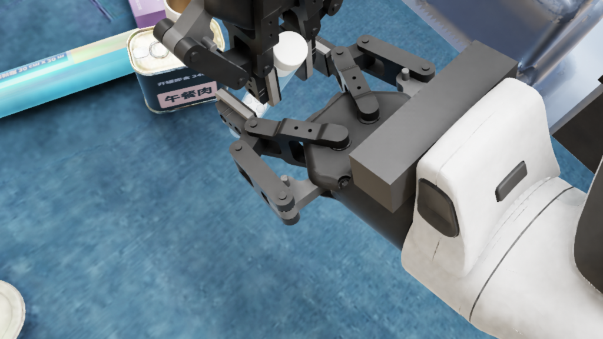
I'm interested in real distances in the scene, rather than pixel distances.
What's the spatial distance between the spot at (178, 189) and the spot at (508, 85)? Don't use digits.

Four hundred forty-five millimetres

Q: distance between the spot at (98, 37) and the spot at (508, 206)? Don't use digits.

Five hundred sixty-five millimetres

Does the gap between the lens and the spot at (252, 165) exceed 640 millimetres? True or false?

False

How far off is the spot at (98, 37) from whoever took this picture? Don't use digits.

Six hundred ninety-nine millimetres

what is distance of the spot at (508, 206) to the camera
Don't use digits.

Two hundred seventy-six millimetres

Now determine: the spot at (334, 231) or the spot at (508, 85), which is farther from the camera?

The spot at (334, 231)

